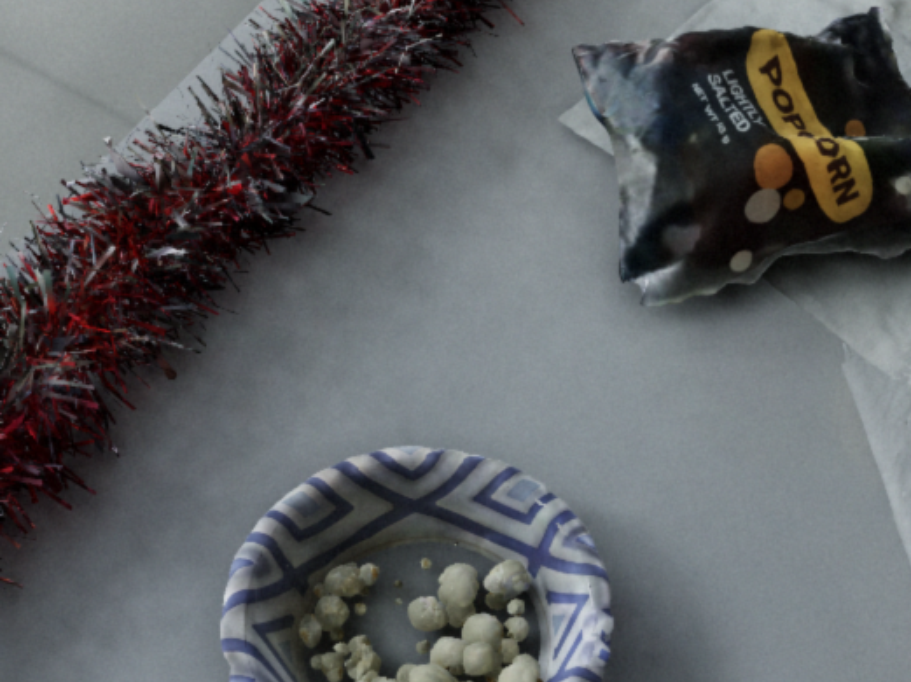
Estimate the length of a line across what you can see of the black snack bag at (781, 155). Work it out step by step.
Physical span ≈ 10.7 cm
Edges: (754, 26), (802, 253)
Span in pixels = √((802 - 754)² + (253 - 26)²) = 232 px
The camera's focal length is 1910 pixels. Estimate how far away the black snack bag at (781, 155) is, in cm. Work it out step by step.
Distance = focal length × physical span / span in pixels = 1910 × 10.7 / 232 = 88.1 cm
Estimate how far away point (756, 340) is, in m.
0.87
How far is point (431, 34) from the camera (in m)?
0.92
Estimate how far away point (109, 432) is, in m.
0.79
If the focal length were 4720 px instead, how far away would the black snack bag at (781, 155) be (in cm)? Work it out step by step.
Distance = focal length × physical span / span in pixels = 4720 × 10.7 / 232 = 217.7 cm
